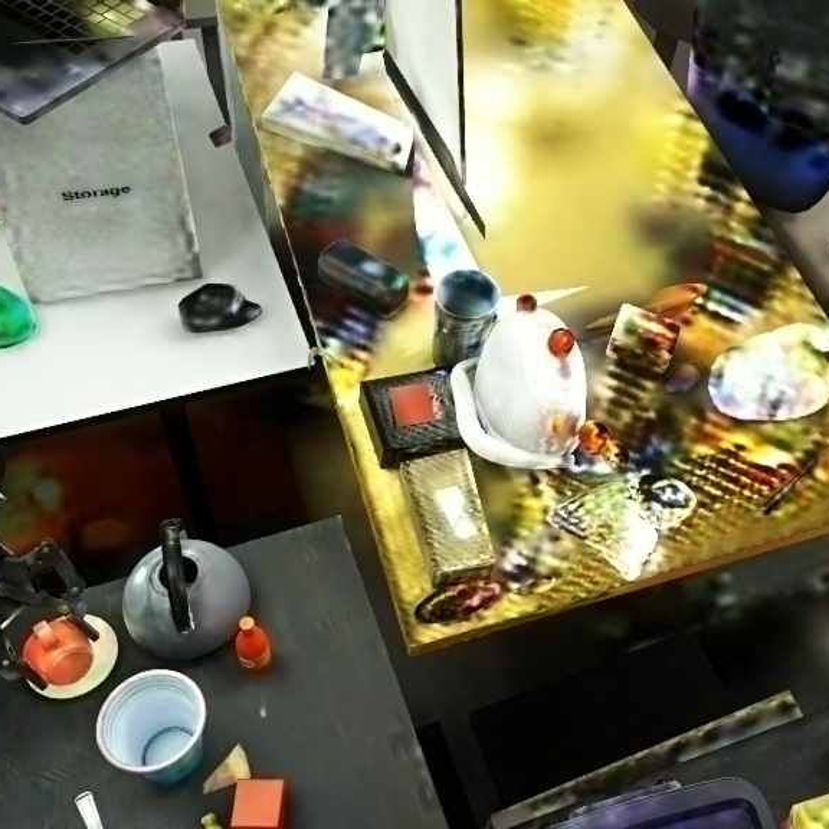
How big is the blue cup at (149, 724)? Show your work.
True size ≈ 10.8 cm
Endpoints: (145, 778), (155, 669)
Apparent size = sqrt((155 - 145)^2 + (778 - 669)^2) = 109 px
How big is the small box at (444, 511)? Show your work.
True size ≈ 16.4 cm
Endpoints: (430, 456), (463, 581)
Apparent size = sqrt((463 - 430)^2 + (581 - 456)^2) = 129 px
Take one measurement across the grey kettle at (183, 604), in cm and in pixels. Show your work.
True size ≈ 13.3 cm
Endpoints: (153, 654), (218, 547)
Apparent size = sqrt((218 - 153)^2 + (654 - 547)^2) = 125 px
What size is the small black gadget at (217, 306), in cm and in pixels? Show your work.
True size ≈ 11.8 cm
Endpoints: (178, 311), (254, 303)
Apparent size = sqrt((254 - 178)^2 + (311 - 303)^2) = 76 px
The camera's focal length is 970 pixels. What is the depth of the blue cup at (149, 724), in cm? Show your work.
Distance from the camera = focal length * true size / apparent size = 970 * 10.8 / 109 = 96.1 cm
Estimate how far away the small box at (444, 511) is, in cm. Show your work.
Distance from the camera = focal length * true size / apparent size = 970 * 16.4 / 129 = 123.3 cm
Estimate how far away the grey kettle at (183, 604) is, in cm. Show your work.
Distance from the camera = focal length * true size / apparent size = 970 * 13.3 / 125 = 103.2 cm
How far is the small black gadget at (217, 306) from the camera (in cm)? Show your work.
Distance from the camera = focal length * true size / apparent size = 970 * 11.8 / 76 = 150.6 cm
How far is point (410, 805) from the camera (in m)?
1.036
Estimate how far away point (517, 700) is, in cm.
183.9
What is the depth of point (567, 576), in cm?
119.2
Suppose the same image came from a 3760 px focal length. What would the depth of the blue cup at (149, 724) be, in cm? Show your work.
Distance from the camera = focal length * true size / apparent size = 3760 * 10.8 / 109 = 372.6 cm
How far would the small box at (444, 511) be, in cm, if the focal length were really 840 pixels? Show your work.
Distance from the camera = focal length * true size / apparent size = 840 * 16.4 / 129 = 106.8 cm
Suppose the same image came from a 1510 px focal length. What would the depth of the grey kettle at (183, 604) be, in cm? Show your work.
Distance from the camera = focal length * true size / apparent size = 1510 * 13.3 / 125 = 160.7 cm
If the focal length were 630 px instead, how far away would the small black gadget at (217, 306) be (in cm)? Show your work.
Distance from the camera = focal length * true size / apparent size = 630 * 11.8 / 76 = 97.8 cm
